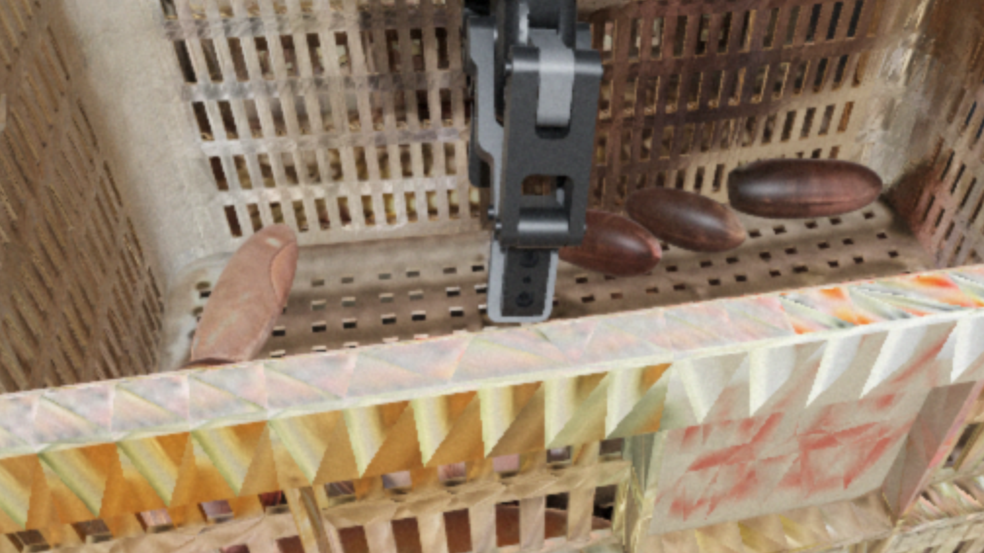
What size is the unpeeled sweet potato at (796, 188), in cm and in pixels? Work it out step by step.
Actual size: about 10.6 cm
Edge pixels: (726, 188), (882, 188)
Size in pixels = 882 - 726 = 156 px
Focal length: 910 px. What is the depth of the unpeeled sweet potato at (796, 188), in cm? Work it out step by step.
Distance from the camera = focal length * actual size / size in pixels = 910 * 10.6 / 156 = 61.8 cm
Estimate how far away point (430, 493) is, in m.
0.23
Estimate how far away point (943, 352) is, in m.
0.22
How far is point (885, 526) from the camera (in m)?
0.28
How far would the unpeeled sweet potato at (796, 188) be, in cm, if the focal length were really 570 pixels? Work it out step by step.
Distance from the camera = focal length * actual size / size in pixels = 570 * 10.6 / 156 = 38.7 cm
